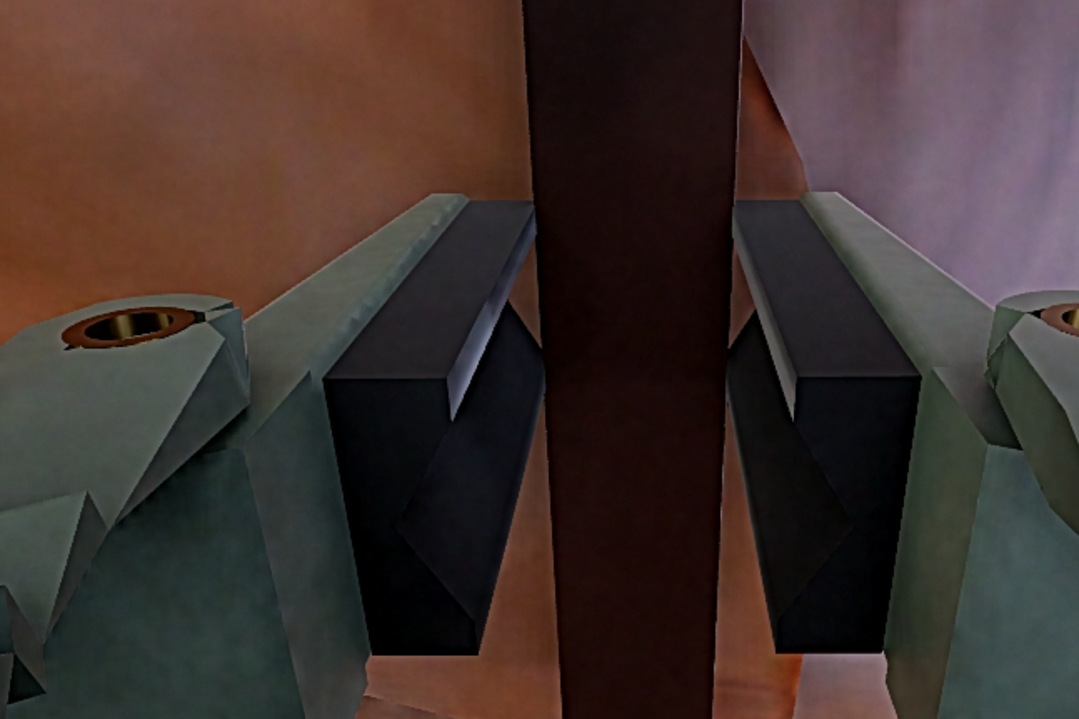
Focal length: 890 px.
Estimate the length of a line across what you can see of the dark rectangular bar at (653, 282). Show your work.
Actual span ≈ 2.2 cm
Opposite edges: (536, 282), (732, 282)
Span in the image = 732 - 536 = 196 px
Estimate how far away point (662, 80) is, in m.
0.089
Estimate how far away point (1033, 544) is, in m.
0.044
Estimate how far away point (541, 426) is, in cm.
13.0
